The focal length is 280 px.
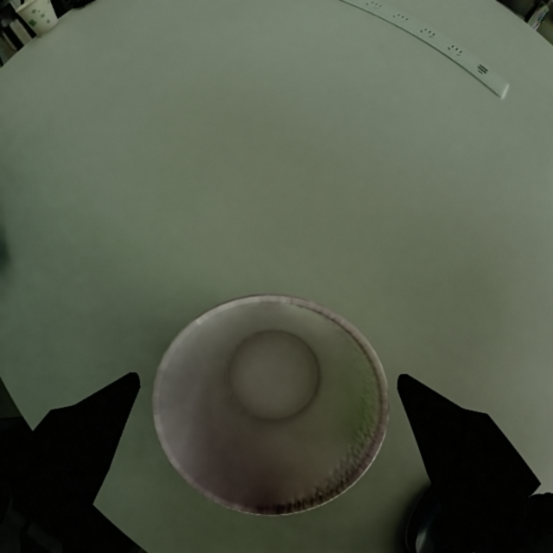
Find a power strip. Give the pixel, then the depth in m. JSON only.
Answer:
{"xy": [439, 38], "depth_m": 0.229}

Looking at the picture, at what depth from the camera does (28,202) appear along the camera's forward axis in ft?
0.604

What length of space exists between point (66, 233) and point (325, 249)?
196 mm

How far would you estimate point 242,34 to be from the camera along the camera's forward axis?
0.221 m

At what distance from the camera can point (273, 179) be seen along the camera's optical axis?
184mm

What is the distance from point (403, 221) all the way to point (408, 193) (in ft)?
0.080

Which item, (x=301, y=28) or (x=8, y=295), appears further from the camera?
(x=301, y=28)

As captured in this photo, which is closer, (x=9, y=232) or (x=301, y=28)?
(x=9, y=232)

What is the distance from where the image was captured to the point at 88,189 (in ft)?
0.605

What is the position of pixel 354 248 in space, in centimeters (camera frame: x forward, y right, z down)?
(17.5, 5.0, -1.8)

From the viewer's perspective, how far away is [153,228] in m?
0.177

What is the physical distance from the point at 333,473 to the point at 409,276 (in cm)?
13.2

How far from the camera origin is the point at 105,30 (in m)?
0.240

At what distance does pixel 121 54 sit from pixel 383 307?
375 mm

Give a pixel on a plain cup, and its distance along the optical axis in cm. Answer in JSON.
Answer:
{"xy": [286, 414], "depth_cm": 14.9}

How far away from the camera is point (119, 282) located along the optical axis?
170 mm

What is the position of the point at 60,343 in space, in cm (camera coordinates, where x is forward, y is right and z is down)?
(16.1, -15.9, 4.9)

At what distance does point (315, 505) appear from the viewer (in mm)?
69

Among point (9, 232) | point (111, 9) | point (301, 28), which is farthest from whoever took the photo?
point (111, 9)
